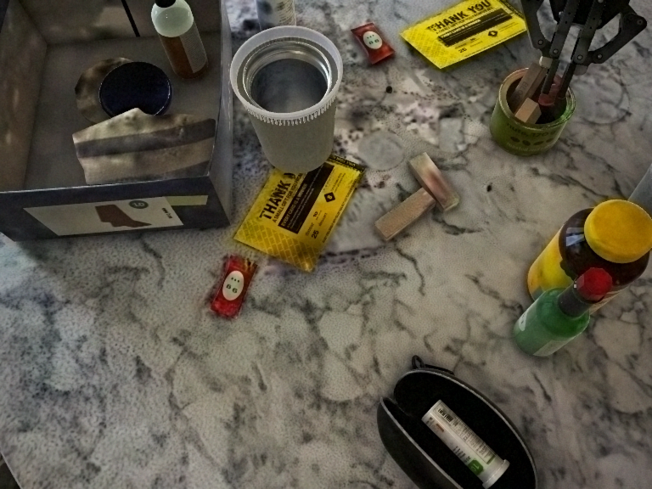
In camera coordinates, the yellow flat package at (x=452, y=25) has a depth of 0.791 m.
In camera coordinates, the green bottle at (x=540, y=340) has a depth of 0.565 m.
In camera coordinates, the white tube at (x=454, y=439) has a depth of 0.561 m.
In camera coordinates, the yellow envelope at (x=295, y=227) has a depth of 0.690 m.
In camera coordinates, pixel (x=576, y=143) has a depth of 0.721 m.
